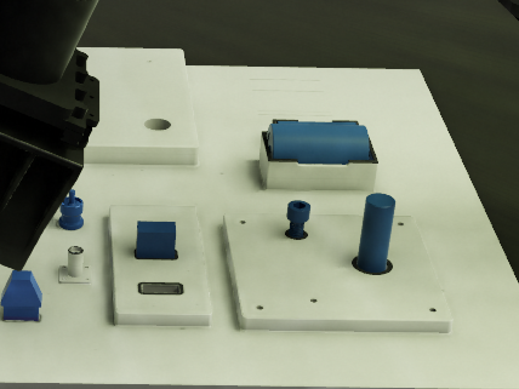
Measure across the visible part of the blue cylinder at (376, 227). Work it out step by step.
Physical size: about 4.4 cm
Edges: (370, 272), (381, 192)
Size in pixels = sqrt((381 - 370)^2 + (272 - 192)^2) = 81 px
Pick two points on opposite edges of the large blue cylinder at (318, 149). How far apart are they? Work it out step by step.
Physical size: about 2.5 cm
Edges: (318, 125), (318, 164)
Size in pixels = 164 - 125 = 39 px
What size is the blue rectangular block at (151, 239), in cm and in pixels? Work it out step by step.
Physical size: about 2.2 cm
Edges: (135, 239), (175, 239)
Size in pixels = 175 - 135 = 40 px
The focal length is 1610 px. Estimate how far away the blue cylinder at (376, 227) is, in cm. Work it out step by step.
Depth = focal length * physical size / size in pixels = 1610 * 4.4 / 81 = 87.5 cm
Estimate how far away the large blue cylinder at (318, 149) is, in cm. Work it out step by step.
Depth = focal length * physical size / size in pixels = 1610 * 2.5 / 39 = 103.2 cm
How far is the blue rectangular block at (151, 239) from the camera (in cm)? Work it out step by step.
Depth = focal length * physical size / size in pixels = 1610 * 2.2 / 40 = 88.6 cm
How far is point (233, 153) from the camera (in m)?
1.01
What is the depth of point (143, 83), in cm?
105.9
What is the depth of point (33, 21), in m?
0.72
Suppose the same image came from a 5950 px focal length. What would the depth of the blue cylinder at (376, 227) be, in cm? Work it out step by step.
Depth = focal length * physical size / size in pixels = 5950 * 4.4 / 81 = 323.2 cm
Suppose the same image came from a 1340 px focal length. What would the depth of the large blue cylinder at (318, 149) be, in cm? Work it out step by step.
Depth = focal length * physical size / size in pixels = 1340 * 2.5 / 39 = 85.9 cm
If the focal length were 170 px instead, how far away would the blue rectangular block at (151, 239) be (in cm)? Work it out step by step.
Depth = focal length * physical size / size in pixels = 170 * 2.2 / 40 = 9.4 cm
